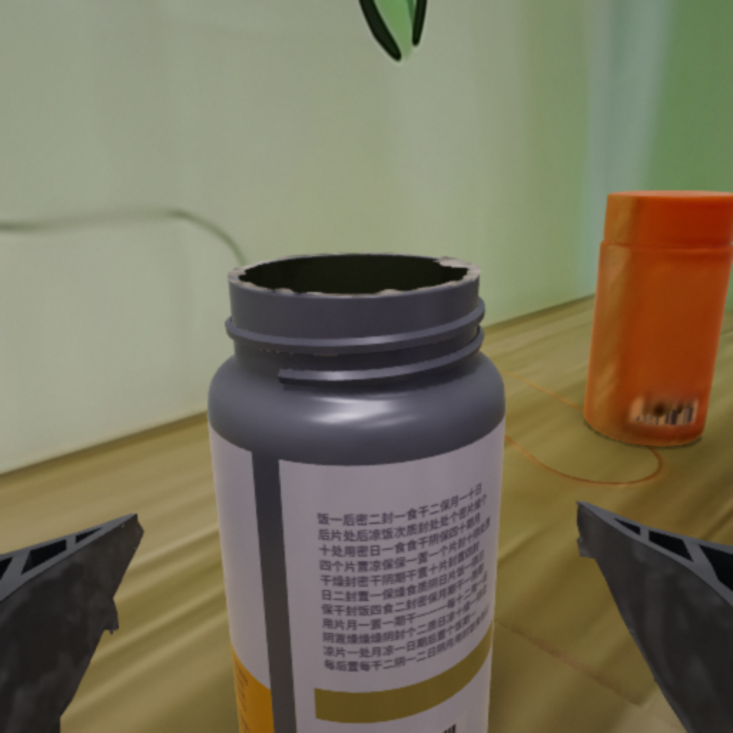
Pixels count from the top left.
In the wrist camera frame, the gripper points at the orange bottle at <677, 295> by going up.
Moving straight along its axis, the tool tip reaches the level of the orange bottle at <677, 295> after 14.0 centimeters.
From the current fingertip position, the spot at pixel <599, 344> is reached by moving 10.7 centimeters to the right, 1.0 centimeters up and 16.4 centimeters forward.
The lateral offset of the orange bottle at <677, 295> from the gripper fingertips is 12.8 centimeters to the right.
